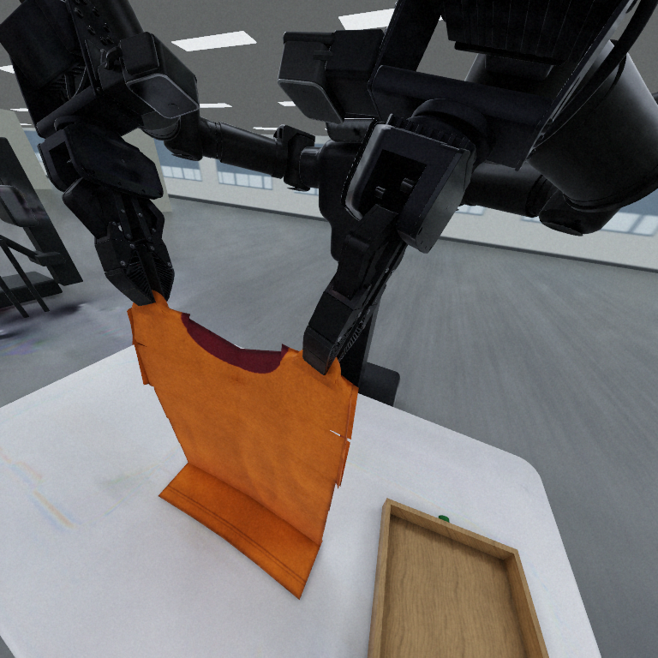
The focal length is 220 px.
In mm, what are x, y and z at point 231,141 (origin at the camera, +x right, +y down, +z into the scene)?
(-240, -463, 554)

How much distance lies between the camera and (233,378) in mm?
290

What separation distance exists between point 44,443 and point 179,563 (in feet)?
1.348

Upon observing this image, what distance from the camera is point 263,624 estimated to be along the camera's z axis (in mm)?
308

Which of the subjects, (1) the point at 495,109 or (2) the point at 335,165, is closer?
(1) the point at 495,109

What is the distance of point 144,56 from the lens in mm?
179

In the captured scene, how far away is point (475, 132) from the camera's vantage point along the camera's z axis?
0.376 ft

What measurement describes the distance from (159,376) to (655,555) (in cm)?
206.1

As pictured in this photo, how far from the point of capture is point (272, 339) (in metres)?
2.109

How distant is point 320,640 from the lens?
0.986ft

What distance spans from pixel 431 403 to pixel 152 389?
5.351ft

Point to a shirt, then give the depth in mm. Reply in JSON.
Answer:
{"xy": [289, 463], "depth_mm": 294}

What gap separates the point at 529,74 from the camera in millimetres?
147

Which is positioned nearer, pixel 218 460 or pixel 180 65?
pixel 180 65

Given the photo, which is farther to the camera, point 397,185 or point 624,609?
point 624,609

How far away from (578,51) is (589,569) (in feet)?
5.642

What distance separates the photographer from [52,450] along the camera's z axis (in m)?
0.466

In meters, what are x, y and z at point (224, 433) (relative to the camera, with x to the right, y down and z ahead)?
(-0.162, 0.161, 0.346)
